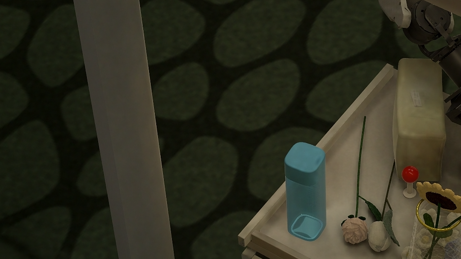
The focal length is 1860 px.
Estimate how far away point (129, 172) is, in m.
3.16
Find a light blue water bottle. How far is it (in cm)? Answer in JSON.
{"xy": [304, 221], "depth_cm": 322.7}
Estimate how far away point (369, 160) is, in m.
3.38
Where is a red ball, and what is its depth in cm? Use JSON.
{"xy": [409, 178], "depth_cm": 327.1}
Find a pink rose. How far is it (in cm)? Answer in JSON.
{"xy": [352, 227], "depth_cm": 323.3}
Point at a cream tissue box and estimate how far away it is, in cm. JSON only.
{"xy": [413, 95], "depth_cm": 330.6}
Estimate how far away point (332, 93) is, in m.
4.66
